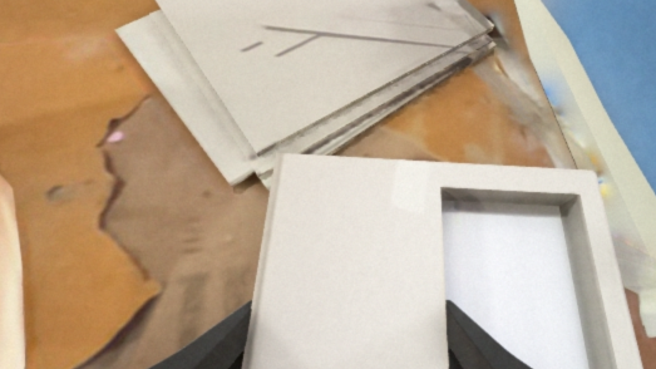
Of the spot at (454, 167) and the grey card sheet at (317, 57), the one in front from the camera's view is the spot at (454, 167).
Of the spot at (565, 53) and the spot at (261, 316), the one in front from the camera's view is the spot at (261, 316).
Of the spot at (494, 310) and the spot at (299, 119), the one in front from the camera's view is the spot at (494, 310).
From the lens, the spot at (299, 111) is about 16.3 cm away.
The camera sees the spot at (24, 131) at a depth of 18.4 cm.
